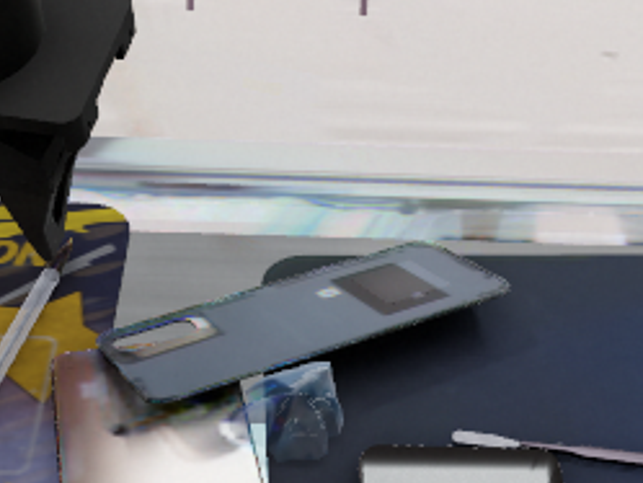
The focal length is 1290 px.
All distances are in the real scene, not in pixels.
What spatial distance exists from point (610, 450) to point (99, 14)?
0.245m

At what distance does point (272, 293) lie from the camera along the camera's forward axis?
21.63 inches

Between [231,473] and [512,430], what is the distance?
111mm

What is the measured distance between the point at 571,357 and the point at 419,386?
67 mm

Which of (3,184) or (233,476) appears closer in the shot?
(3,184)

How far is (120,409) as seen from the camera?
493 mm

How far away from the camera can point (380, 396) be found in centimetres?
50.9

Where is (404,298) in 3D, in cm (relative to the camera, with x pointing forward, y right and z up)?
(53.0, 3.4, -2.3)

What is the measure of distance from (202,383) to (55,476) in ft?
0.208

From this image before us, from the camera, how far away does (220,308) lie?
1.771 feet

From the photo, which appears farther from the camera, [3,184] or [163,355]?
[163,355]

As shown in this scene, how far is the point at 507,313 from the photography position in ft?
1.814

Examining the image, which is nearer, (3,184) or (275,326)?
(3,184)

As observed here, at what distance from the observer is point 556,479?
0.466 metres

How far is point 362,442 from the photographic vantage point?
48.9 cm

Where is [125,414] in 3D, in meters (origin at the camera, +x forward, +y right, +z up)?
(0.491, -0.075, -0.066)

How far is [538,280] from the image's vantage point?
0.572 meters
